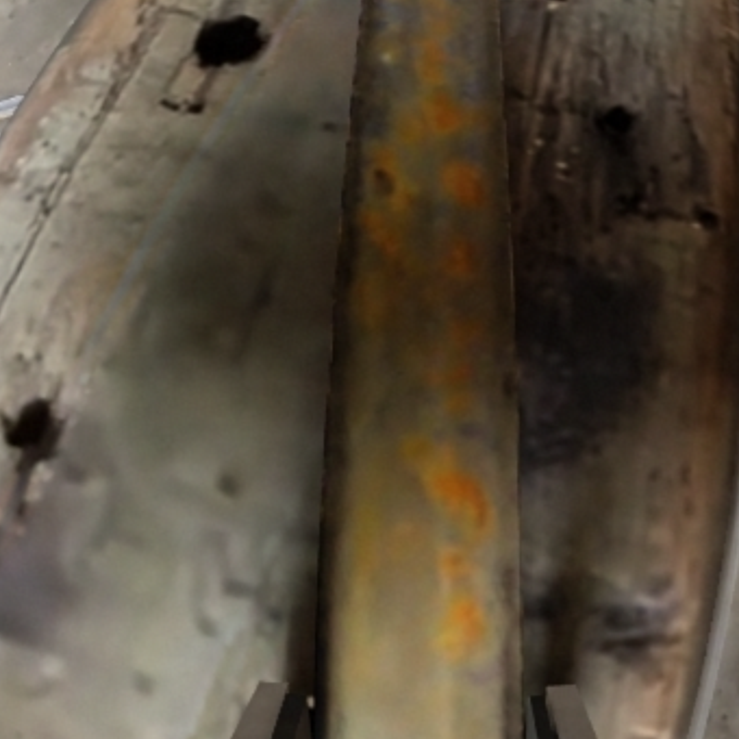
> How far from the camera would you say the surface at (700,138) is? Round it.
14 centimetres.
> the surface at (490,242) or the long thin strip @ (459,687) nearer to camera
The long thin strip @ (459,687).
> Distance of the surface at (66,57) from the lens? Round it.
16 centimetres.
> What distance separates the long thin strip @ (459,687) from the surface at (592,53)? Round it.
13 centimetres.
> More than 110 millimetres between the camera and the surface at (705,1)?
Yep.
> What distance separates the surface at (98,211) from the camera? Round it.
14 centimetres.
